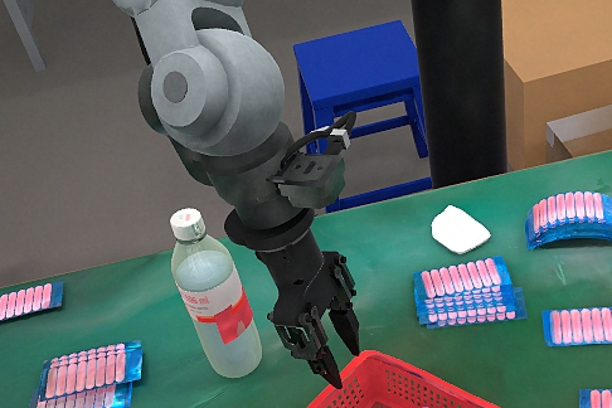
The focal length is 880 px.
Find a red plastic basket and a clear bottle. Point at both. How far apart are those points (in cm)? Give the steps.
Red plastic basket: at (372, 384), depth ≈ 97.6 cm
Clear bottle: at (221, 287), depth ≈ 93.5 cm
Gap across the image ≈ 19.3 cm
Depth gap = 97.6 - 93.5 = 4.1 cm
Distance = √(gap across the image² + depth gap²) = √(19.3² + 4.1²) = 19.7 cm
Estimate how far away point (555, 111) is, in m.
2.266
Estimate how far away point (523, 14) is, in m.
2.420
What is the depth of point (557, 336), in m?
1.018
